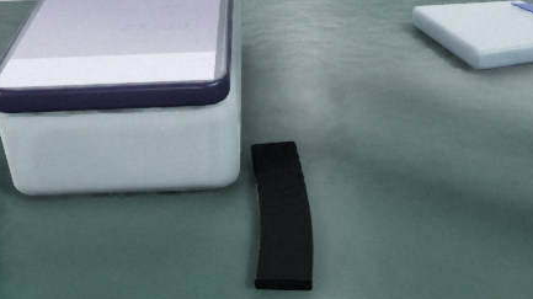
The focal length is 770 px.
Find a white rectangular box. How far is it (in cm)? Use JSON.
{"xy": [96, 144], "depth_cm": 24.2}
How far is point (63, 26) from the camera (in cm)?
27.2
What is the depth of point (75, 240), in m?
0.237
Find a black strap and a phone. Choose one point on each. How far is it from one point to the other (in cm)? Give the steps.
Black strap: pixel (283, 238), depth ≈ 22.7 cm
Phone: pixel (75, 51), depth ≈ 25.4 cm
Difference in the image plane ≈ 9.1 cm
Depth difference = 25.4 − 22.7 = 2.7 cm
Straight-line distance = √(difference in the image plane² + depth difference²) = √(9.1² + 2.7²) = 9.5 cm
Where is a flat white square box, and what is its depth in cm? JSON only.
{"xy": [481, 49], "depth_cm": 31.7}
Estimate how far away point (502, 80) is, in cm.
31.6
